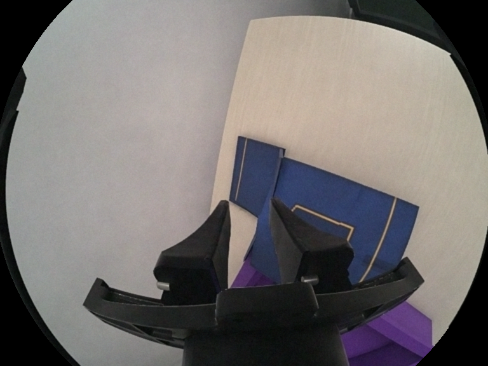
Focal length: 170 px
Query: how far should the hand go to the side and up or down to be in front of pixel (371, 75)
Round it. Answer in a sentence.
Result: To center pixel (371, 75) on the tool axis, the gripper moves 6 inches to the right and 5 inches up.
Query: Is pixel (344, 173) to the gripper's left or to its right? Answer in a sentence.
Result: Aligning the TCP with pixel (344, 173) requires a shift to the right.
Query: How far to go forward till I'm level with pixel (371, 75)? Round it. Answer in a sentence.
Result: Looking down the gripper's axis, the fingertips are behind pixel (371, 75) by 3 inches.
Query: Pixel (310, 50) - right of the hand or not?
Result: yes
